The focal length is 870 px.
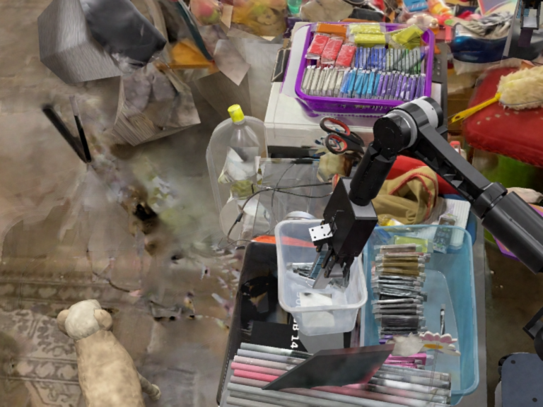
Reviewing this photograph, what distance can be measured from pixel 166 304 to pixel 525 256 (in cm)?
191.9

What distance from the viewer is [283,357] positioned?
125.8 centimetres

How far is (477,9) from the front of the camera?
3.009 meters

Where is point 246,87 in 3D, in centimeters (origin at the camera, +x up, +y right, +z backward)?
(42.0, -9.1, -315.8)

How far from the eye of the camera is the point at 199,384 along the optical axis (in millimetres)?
2772

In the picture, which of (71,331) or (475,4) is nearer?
(71,331)

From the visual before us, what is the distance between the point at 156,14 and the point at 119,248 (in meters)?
0.839

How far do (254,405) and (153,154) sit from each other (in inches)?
90.79

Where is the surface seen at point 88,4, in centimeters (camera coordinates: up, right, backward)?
(68.8, -63.4, -302.1)

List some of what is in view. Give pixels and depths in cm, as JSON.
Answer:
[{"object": "red packet", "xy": [335, 40], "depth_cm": 192.1}, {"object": "light blue packet", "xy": [349, 88], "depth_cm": 182.8}, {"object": "dark grey tablet", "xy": [360, 358], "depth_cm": 118.8}, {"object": "yellow handled duster", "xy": [510, 92], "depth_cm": 266.5}, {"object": "yellow packet", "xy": [374, 27], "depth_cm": 194.6}]

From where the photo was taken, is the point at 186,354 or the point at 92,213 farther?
the point at 92,213

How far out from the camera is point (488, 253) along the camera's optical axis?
3031 mm

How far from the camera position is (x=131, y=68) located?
2805mm

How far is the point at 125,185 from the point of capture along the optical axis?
10.941 ft

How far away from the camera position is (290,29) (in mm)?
2864

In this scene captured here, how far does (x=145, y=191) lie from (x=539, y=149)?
1.455 meters

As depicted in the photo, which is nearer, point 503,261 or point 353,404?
point 353,404

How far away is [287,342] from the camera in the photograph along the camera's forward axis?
1581 millimetres
